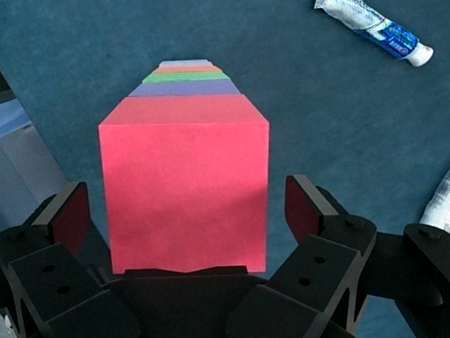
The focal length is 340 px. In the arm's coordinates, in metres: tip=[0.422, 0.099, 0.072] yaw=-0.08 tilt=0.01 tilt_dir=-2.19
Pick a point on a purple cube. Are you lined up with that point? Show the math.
Purple cube: pixel (154, 88)
Spot straight below the gripper: (187, 148)
Error right in the picture ≈ -0.023 m
Error up in the picture ≈ 0.034 m
Picture right, in the arm's axes = (cos(yaw), sin(yaw)) = (cos(-0.08), sin(-0.08)) = (0.997, -0.080)
Picture up, in the arm's axes = (-sin(yaw), cos(yaw)) = (0.080, 0.997)
Move = error right · picture right + error up · picture up = -0.023 · (0.997, -0.080) + 0.034 · (0.080, 0.997) = (-0.020, 0.036) m
Goal = tip + move = (0.422, 0.099) + (-0.020, 0.036) = (0.402, 0.135) m
Length of the move = √((-0.020)² + 0.036²) = 0.041 m
Lined up (within 0.02 m)? 0.041 ≥ 0.02, so no
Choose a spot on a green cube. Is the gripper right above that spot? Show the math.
Green cube: pixel (213, 75)
Spot straight below the gripper: (187, 148)
Error right in the picture ≈ 0.023 m
Error up in the picture ≈ 0.035 m
Picture right, in the arm's axes = (cos(yaw), sin(yaw)) = (cos(-0.08), sin(-0.08)) = (0.997, -0.080)
Picture up, in the arm's axes = (-sin(yaw), cos(yaw)) = (0.080, 0.997)
Move = error right · picture right + error up · picture up = 0.023 · (0.997, -0.080) + 0.035 · (0.080, 0.997) = (0.026, 0.033) m
Goal = tip + move = (0.422, 0.099) + (0.026, 0.033) = (0.448, 0.132) m
Length of the move = √(0.026² + 0.033²) = 0.042 m
Lined up (within 0.02 m)? 0.042 ≥ 0.02, so no
